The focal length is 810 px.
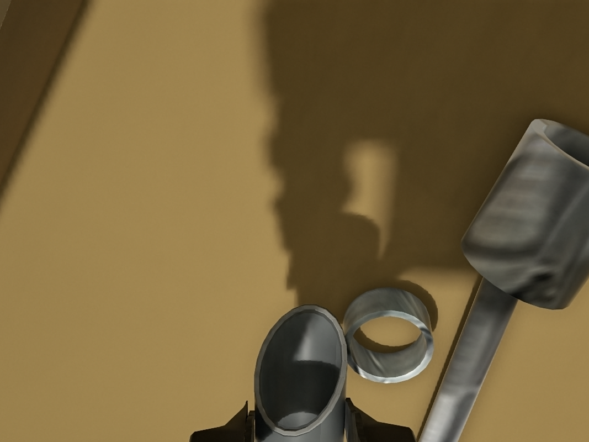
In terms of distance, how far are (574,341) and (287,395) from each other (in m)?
0.091

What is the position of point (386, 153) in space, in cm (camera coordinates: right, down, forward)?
(2.5, -1.8, 21.8)

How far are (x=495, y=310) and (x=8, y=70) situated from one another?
140 mm

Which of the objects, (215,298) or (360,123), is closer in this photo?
(360,123)

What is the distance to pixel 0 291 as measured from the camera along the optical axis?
0.809ft

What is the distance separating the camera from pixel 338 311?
243mm

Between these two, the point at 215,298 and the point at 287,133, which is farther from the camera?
the point at 215,298

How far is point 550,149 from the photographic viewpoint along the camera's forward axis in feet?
0.618

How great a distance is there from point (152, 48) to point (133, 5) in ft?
0.038

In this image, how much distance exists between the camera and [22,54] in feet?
0.512

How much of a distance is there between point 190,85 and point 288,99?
0.085 ft

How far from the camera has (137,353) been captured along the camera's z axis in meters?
0.254

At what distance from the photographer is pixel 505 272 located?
199 millimetres

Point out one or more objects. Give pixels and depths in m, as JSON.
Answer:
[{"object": "grey hollow cylinder", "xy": [554, 254], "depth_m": 0.193}, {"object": "grey pipe ring", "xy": [377, 307], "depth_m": 0.229}]

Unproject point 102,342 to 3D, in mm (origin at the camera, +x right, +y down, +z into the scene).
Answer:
(-60, 38, 253)

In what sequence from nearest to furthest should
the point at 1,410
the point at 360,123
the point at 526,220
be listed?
the point at 526,220 → the point at 360,123 → the point at 1,410

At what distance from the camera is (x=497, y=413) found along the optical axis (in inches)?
10.11

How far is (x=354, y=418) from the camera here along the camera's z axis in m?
0.172
